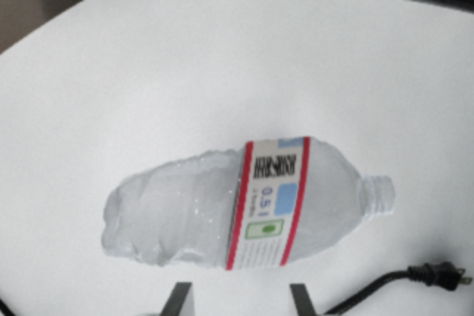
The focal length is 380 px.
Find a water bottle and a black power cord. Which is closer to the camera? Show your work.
Water bottle: pixel (200, 209), depth ≈ 21.2 cm
Black power cord: pixel (427, 272), depth ≈ 25.7 cm
Depths: 21.2 < 25.7
Answer: water bottle
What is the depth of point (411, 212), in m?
0.268
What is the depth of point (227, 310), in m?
0.279
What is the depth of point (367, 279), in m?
0.278
